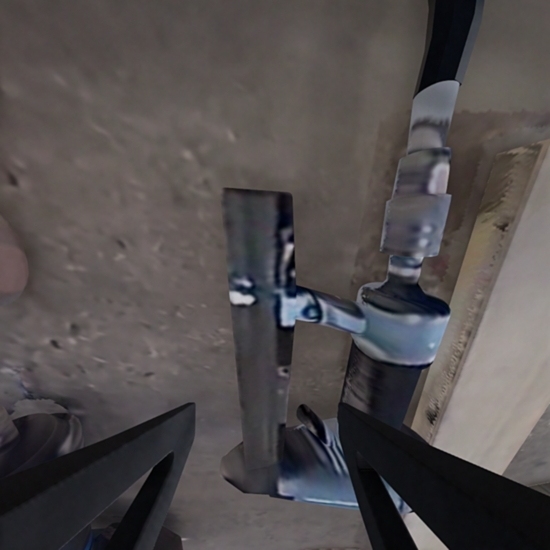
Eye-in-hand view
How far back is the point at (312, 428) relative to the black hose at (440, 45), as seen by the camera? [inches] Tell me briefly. That's about 2 inches.
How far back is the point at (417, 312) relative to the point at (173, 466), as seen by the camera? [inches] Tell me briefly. That's about 1 inch.
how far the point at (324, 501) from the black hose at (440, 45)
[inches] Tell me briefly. Looks like 9 inches.
